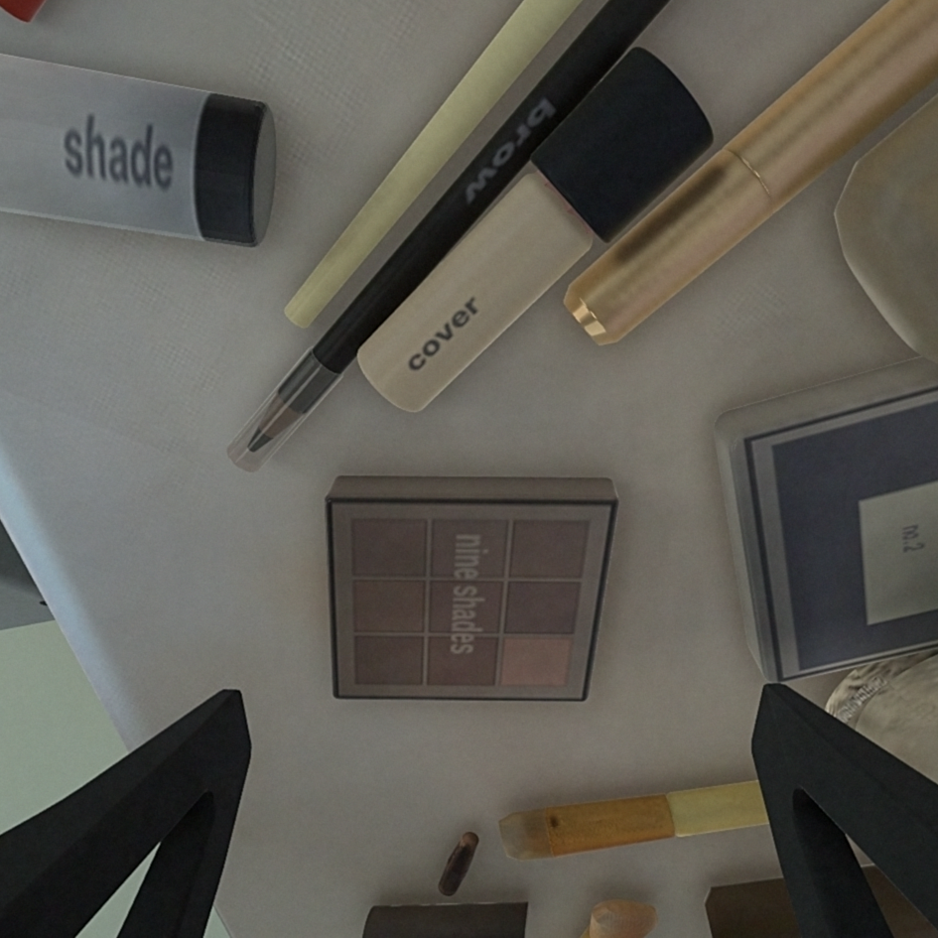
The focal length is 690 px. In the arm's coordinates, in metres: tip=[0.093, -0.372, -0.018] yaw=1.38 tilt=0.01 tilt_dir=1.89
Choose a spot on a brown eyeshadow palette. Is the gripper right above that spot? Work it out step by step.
Brown eyeshadow palette: at (476, 556)
Where the gripper would land: (495, 562)
Offset right in the picture ≈ -0.004 m
Offset up in the picture ≈ 0.002 m
Picture right, in the arm's axes = (cos(yaw), sin(yaw)) = (cos(1.38), sin(1.38)) = (0.190, 0.982)
Picture up, in the arm's axes = (-sin(yaw), cos(yaw)) = (-0.982, 0.190)
Move = offset right * picture right + offset up * picture up = -0.004 * (0.190, 0.982) + 0.002 * (-0.982, 0.190) = (-0.003, -0.004) m
Target = tip + move = (0.093, -0.372) + (-0.003, -0.004) = (0.090, -0.376) m
Distance to move = sqrt((-0.003)^2 + (-0.004)^2) = 0.005 m
Lined up (within 0.02 m)? 0.005 < 0.02, so yes
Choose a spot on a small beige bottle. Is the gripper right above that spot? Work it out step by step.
Small beige bottle: at (531, 246)
Where the gripper would land: (495, 562)
Offset right in the picture ≈ 0.006 m
Offset up in the picture ≈ 0.068 m
Picture right, in the arm's axes = (cos(yaw), sin(yaw)) = (cos(1.38), sin(1.38)) = (0.190, 0.982)
Picture up, in the arm's axes = (-sin(yaw), cos(yaw)) = (-0.982, 0.190)
Move = offset right * picture right + offset up * picture up = 0.006 * (0.190, 0.982) + 0.068 * (-0.982, 0.190) = (-0.066, 0.019) m
Target = tip + move = (0.093, -0.372) + (-0.066, 0.019) = (0.027, -0.353) m
Distance to move = sqrt((-0.066)^2 + 0.019^2) = 0.069 m
Lined up (within 0.02 m)? 0.069 >= 0.02, so no
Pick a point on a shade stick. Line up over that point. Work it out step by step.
Shade stick: at (143, 127)
Where the gripper would land: (495, 562)
Offset right in the picture ≈ -0.056 m
Offset up in the picture ≈ 0.087 m
Picture right, in the arm's axes = (cos(yaw), sin(yaw)) = (cos(1.38), sin(1.38)) = (0.190, 0.982)
Picture up, in the arm's axes = (-sin(yaw), cos(yaw)) = (-0.982, 0.190)
Move = offset right * picture right + offset up * picture up = -0.056 * (0.190, 0.982) + 0.087 * (-0.982, 0.190) = (-0.096, -0.038) m
Target = tip + move = (0.093, -0.372) + (-0.096, -0.038) = (-0.003, -0.410) m
Distance to move = sqrt((-0.096)^2 + (-0.038)^2) = 0.103 m
Lined up before the move (within 0.02 m)? 0.103 >= 0.02, so no
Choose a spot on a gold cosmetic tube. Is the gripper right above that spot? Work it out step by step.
Gold cosmetic tube: at (669, 255)
Where the gripper would land: (495, 562)
Offset right in the picture ≈ 0.031 m
Offset up in the picture ≈ 0.066 m
Picture right, in the arm's axes = (cos(yaw), sin(yaw)) = (cos(1.38), sin(1.38)) = (0.190, 0.982)
Picture up, in the arm's axes = (-sin(yaw), cos(yaw)) = (-0.982, 0.190)
Move = offset right * picture right + offset up * picture up = 0.031 * (0.190, 0.982) + 0.066 * (-0.982, 0.190) = (-0.059, 0.043) m
Target = tip + move = (0.093, -0.372) + (-0.059, 0.043) = (0.034, -0.329) m
Distance to move = sqrt((-0.059)^2 + 0.043^2) = 0.073 m
Lined up (within 0.02 m)? 0.073 >= 0.02, so no
